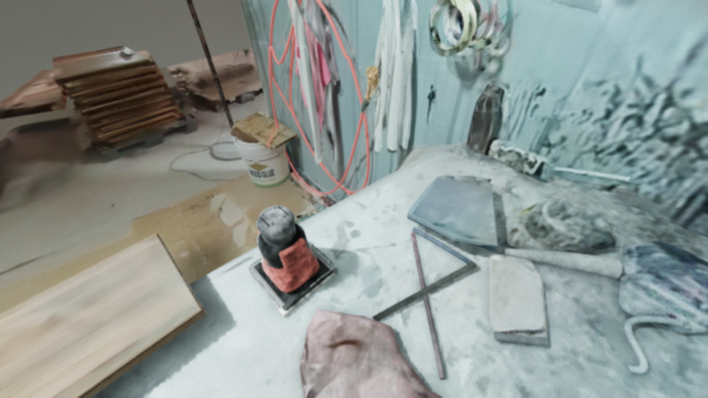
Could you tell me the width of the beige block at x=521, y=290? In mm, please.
76 millimetres
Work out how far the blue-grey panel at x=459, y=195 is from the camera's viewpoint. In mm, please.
502 millimetres
